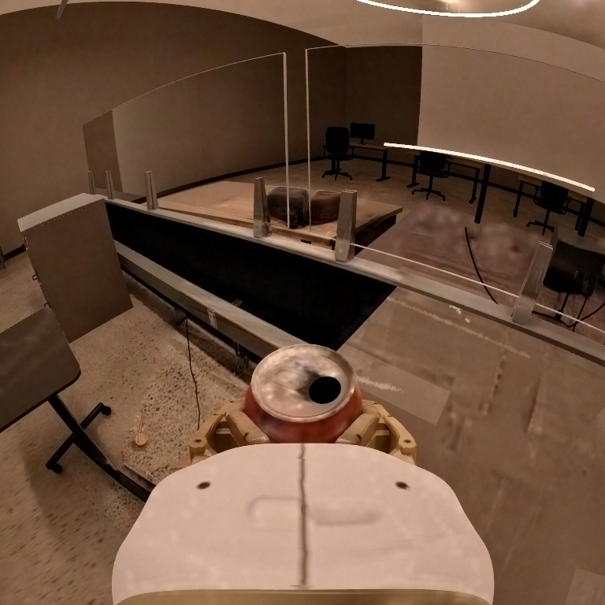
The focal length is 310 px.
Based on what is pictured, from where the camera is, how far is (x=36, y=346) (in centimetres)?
77.4

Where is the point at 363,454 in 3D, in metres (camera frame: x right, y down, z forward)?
(0.016, 0.039, 0.072)

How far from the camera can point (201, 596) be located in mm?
27

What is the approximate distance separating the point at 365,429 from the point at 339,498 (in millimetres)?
76

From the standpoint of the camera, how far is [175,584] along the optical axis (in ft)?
0.10

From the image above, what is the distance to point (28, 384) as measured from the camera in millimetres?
634

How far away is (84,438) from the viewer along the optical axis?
81.8cm

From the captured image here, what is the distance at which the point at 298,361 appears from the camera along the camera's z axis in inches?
6.78

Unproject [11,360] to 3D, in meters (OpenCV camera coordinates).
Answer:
(-0.994, 0.198, 0.703)

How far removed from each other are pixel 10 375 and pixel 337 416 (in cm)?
109.3

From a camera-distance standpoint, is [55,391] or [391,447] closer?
[391,447]

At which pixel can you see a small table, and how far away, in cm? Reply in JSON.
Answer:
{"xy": [35, 356], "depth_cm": 73.4}

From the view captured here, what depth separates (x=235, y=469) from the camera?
0.206 feet

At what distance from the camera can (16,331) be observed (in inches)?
32.67

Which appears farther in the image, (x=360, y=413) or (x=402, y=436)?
(x=360, y=413)

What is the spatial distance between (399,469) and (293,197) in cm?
138.6

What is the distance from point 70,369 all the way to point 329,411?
2.980 ft

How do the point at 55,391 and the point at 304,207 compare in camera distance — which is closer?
the point at 55,391
